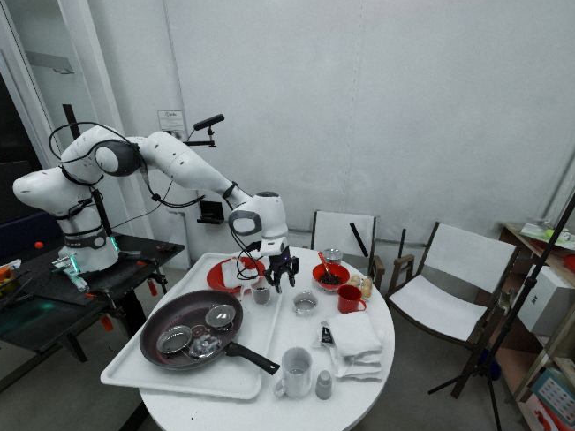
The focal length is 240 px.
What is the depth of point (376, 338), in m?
0.723
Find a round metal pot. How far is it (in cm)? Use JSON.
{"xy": [303, 301], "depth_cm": 96.1}
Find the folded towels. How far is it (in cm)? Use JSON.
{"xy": [349, 328], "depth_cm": 76.2}
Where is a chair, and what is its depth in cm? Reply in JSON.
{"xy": [408, 299], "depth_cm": 143.5}
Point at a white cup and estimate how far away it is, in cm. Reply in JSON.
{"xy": [299, 382], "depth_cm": 61.0}
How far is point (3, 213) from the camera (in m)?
1.057
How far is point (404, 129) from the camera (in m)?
1.448
